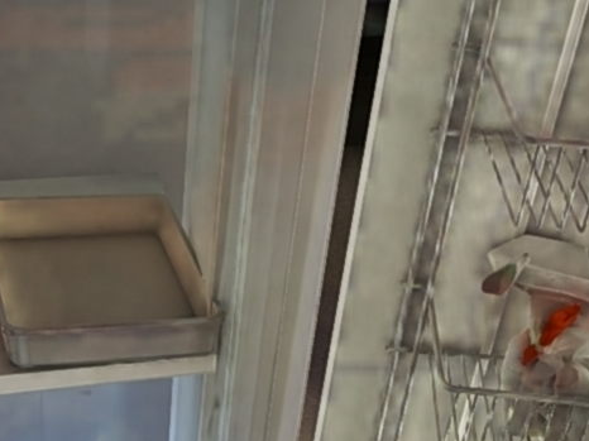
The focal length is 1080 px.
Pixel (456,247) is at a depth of 31.5 inches.
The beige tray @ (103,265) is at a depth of 38.2 inches.
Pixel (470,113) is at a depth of 27.8 inches.
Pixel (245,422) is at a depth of 37.1 inches.
